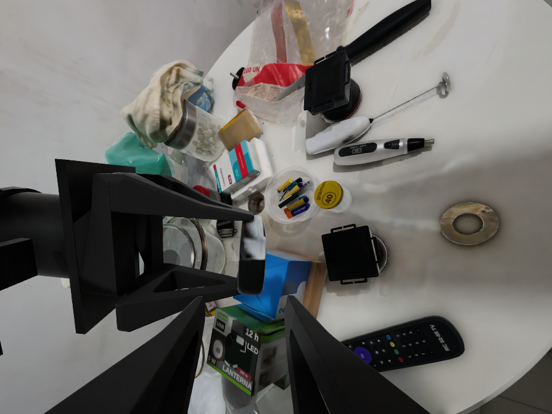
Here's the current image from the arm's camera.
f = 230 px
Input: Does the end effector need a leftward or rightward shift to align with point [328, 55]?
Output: Right.
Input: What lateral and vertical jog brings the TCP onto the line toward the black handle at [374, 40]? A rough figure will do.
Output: Right 18 cm / up 18 cm.
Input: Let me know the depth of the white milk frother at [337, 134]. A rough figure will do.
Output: Approx. 36 cm.
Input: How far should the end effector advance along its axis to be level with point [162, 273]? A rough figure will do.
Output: Approx. 6 cm.
